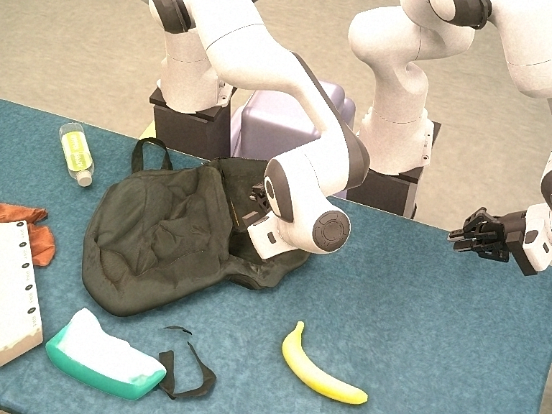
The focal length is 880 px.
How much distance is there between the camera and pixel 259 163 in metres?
1.84

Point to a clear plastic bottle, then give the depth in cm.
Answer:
(80, 156), 190.9 cm

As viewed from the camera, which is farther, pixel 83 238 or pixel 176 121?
pixel 176 121

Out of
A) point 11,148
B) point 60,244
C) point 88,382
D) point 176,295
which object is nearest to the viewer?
point 88,382

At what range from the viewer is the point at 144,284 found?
5.484 feet

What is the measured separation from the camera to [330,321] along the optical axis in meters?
1.70

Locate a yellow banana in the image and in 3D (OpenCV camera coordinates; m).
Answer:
(321,385), at (0.081, 0.318, 1.572)

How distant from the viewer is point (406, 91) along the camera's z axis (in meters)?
1.82

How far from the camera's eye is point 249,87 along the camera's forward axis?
1494mm

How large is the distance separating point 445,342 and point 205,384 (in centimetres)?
46.4

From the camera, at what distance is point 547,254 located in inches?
63.31

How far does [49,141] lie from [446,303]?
0.96 metres

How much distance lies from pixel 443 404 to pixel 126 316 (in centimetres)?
61.1

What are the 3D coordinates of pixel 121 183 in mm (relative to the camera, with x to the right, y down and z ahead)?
(-326, -49, 1857)

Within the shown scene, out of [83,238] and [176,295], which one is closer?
[176,295]

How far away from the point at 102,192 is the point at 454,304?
783mm

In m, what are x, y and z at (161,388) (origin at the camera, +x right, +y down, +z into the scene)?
(-0.207, 0.327, 1.589)

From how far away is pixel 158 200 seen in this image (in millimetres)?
1819

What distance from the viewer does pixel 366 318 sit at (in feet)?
5.62
